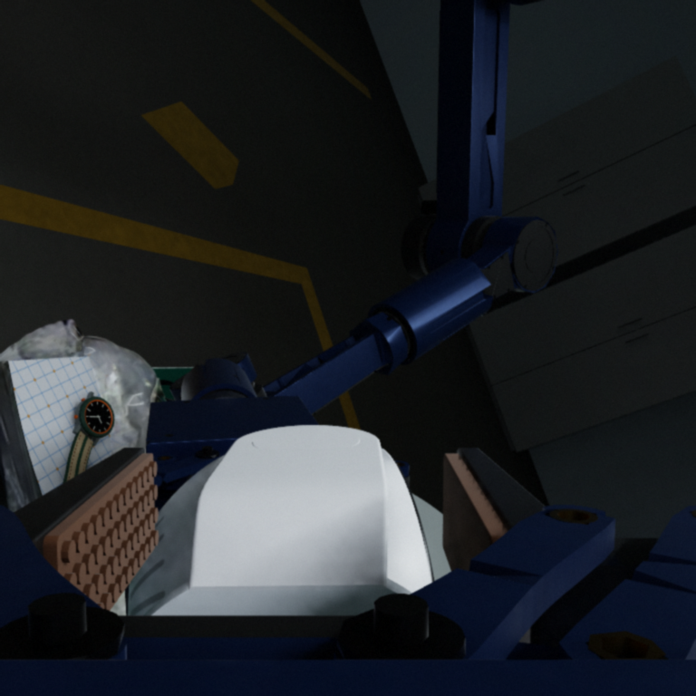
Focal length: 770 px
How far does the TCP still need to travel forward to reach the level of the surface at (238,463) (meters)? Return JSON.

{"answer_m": 0.036}

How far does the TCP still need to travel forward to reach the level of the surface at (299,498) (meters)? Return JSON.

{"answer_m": 0.010}

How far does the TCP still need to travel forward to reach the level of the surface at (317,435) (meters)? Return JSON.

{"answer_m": 0.069}

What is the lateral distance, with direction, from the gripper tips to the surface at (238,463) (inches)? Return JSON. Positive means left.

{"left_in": 0.7}

